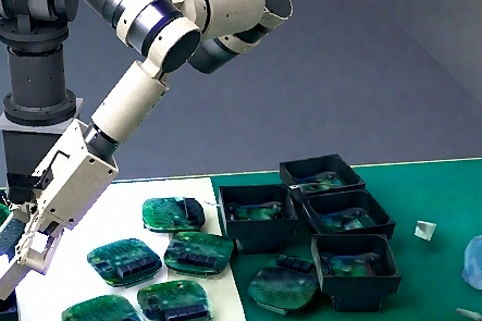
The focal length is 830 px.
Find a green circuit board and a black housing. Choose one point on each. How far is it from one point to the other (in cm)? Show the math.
Green circuit board: pixel (123, 261), depth ≈ 101.8 cm
Black housing: pixel (359, 285), depth ≈ 94.8 cm
Offset across the image ≈ 27.8 cm
Depth offset = 101.8 - 94.8 = 7.0 cm
Distance = √(offset across the image² + depth offset²) = √(27.8² + 7.0²) = 28.7 cm
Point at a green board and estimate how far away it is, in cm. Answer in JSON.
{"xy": [277, 295], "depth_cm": 96.6}
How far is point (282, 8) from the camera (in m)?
1.016
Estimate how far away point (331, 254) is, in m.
1.027
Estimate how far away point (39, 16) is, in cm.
143.1
